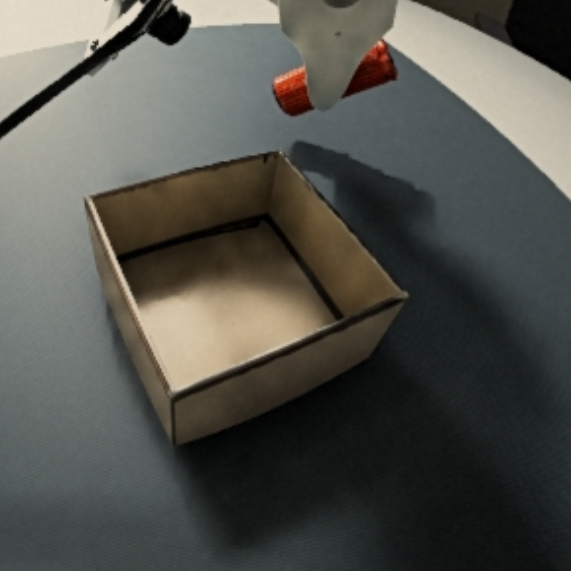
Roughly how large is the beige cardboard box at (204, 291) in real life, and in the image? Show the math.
True size ≈ 6.9 cm
Edge pixels: (118, 328), (352, 228)
Size in the image = sqrt((352 - 118)^2 + (328 - 228)^2) = 254 px
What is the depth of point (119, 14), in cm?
13.4
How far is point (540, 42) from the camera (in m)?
0.951
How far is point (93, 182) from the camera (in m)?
0.168
